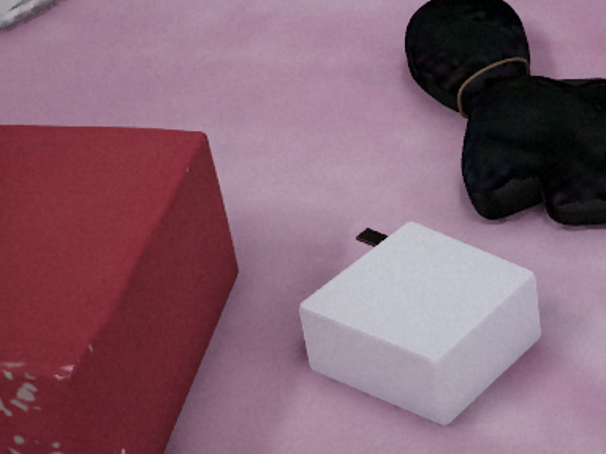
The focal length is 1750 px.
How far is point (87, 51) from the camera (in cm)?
71.3
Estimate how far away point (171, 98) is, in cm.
67.3
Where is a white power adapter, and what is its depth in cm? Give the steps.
Pixel: (402, 310)
Edge pixels: (330, 281), (516, 360)
Apparent size = √((516 − 330)² + (360 − 281)²) = 202 px
Real size ≈ 6.0 cm
Depth = focal length × real size ÷ apparent size = 1750 × 6.0 ÷ 202 = 52.0 cm
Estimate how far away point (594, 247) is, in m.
0.564
